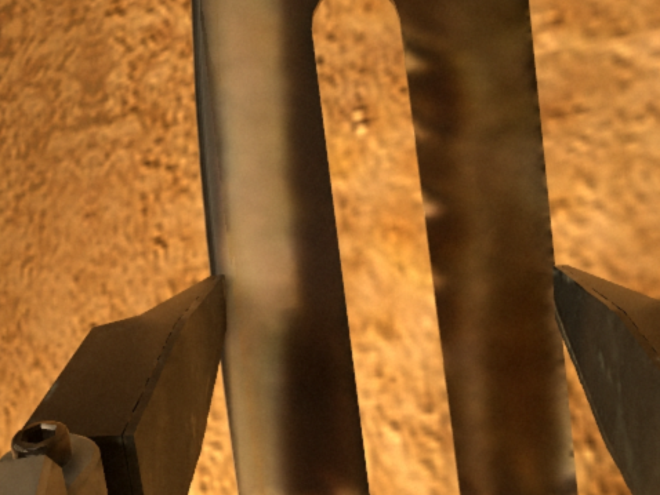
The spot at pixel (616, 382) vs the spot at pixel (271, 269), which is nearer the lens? The spot at pixel (616, 382).
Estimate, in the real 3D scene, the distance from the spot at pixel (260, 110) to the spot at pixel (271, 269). 2.8 cm.
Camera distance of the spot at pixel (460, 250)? 13.4 cm.
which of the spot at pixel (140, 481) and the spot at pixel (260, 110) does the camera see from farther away The spot at pixel (260, 110).
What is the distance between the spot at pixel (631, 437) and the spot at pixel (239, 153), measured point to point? 7.8 cm.
